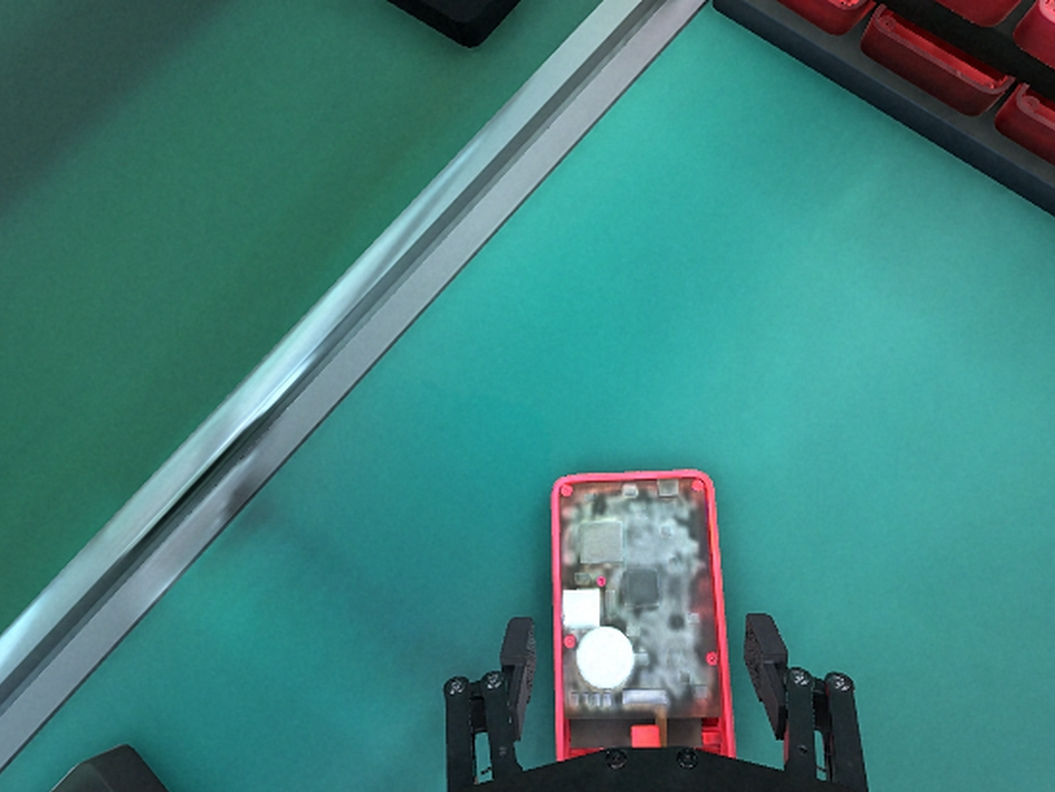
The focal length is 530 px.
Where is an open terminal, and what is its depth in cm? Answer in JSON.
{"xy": [660, 666], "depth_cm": 19.1}
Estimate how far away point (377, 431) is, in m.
0.225
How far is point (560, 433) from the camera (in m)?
0.221
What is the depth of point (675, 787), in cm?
11.3
